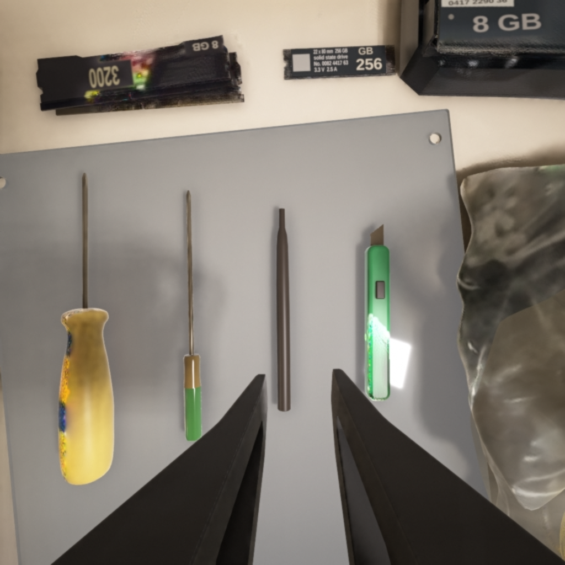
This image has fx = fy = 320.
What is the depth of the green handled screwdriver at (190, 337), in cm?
21.5
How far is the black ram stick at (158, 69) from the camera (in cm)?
21.6
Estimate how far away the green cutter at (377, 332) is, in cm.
21.4
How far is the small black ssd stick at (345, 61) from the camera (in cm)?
22.9
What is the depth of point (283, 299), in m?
0.216
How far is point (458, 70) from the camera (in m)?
0.202
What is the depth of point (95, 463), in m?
0.199
